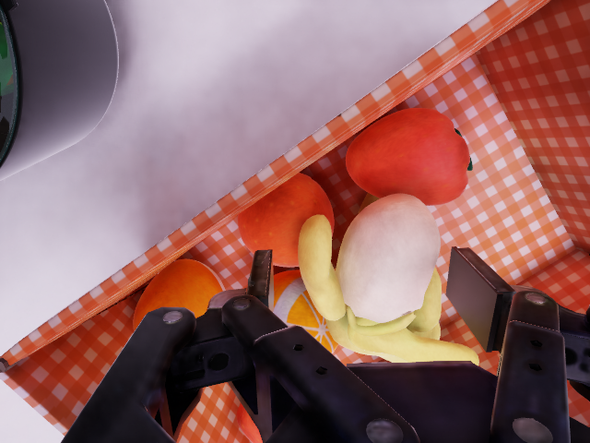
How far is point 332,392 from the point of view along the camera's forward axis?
0.08 metres

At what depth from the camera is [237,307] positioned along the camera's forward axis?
11.5 cm

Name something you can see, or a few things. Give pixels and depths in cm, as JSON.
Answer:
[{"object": "banana toy", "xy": [394, 306], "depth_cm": 17.5}, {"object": "red plush strawberry", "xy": [438, 150], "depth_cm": 17.0}]

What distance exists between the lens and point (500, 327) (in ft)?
0.42

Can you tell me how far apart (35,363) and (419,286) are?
0.16 meters

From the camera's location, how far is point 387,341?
0.18 m

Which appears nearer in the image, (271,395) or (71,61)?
(271,395)

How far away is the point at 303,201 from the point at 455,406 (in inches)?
4.66

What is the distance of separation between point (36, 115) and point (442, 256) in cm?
20.5

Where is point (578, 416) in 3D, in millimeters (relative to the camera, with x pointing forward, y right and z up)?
(181, 124, -85)

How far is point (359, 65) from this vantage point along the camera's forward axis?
0.21 metres

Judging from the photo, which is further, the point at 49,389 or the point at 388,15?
the point at 388,15

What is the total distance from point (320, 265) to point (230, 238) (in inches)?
3.33

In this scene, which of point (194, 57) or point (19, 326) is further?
point (19, 326)

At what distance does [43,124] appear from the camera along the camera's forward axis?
5.93 inches

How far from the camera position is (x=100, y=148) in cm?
22.7

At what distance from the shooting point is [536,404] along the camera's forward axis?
0.250 feet

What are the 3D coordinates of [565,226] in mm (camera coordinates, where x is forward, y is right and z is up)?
(228, 148, -3)
